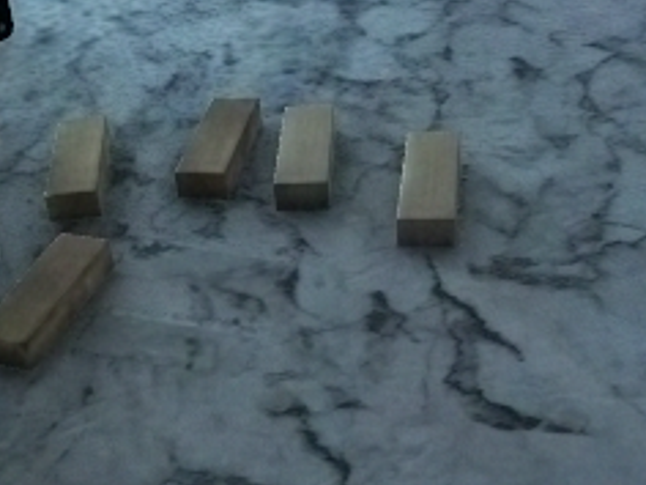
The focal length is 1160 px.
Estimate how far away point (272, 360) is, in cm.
46.2
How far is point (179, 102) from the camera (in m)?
0.64
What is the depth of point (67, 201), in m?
0.55
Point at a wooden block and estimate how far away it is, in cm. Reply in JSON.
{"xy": [209, 168], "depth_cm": 55.4}
